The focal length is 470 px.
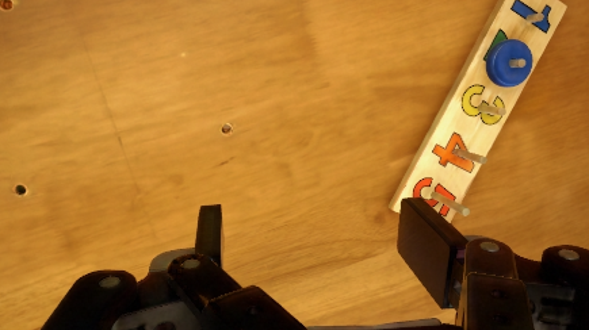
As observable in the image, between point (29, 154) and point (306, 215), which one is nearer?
point (29, 154)

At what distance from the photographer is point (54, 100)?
13.46 inches

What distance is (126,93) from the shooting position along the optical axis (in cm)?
35.1

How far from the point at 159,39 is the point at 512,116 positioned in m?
0.304

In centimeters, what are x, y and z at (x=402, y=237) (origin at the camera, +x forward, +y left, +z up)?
(16.7, -3.8, -2.5)

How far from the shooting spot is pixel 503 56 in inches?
15.13

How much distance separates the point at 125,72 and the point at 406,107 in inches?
8.89

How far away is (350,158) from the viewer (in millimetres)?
397

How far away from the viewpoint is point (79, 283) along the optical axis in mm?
106

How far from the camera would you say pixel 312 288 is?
41.0 centimetres

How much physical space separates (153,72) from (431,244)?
0.271 metres

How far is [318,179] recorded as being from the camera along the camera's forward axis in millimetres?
394

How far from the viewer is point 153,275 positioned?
0.120 m

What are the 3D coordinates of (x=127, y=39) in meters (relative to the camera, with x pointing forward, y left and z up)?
(0.345, 0.122, 0.092)

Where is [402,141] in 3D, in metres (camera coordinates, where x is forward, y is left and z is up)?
(0.404, -0.091, 0.020)

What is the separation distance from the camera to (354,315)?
422 millimetres

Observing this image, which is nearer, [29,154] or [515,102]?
[29,154]

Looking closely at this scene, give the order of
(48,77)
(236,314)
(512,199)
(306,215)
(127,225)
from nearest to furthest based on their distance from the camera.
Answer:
(236,314), (48,77), (127,225), (306,215), (512,199)

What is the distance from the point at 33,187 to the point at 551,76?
437 mm

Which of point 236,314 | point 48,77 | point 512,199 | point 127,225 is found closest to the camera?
point 236,314

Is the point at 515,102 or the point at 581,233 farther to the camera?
the point at 581,233

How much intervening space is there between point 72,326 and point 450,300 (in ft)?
0.327
